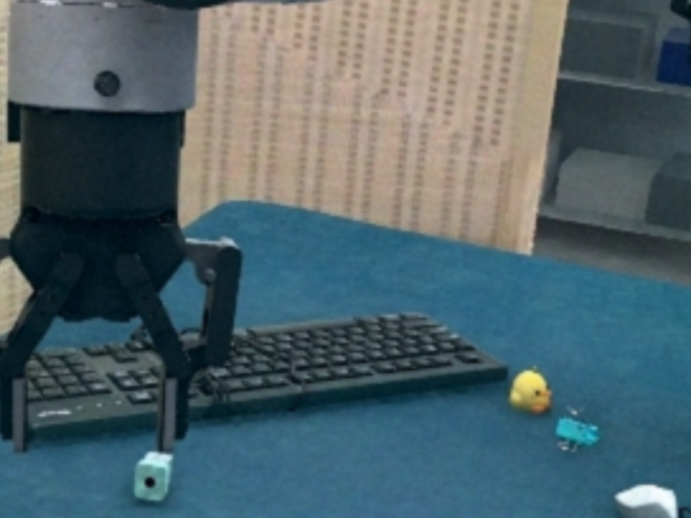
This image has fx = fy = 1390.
Distance (the black keyboard at (349, 366), the teal binder clip at (588, 438)): 0.21 m
which farther pixel (280, 151) vs the teal binder clip at (588, 438): pixel (280, 151)
pixel (82, 57) / pixel (280, 151) distance: 1.20 m
pixel (456, 184) distance from lens: 1.71 m
the black keyboard at (349, 366) or pixel (463, 267) in front: the black keyboard at (349, 366)
range to pixel (82, 328): 1.28 m
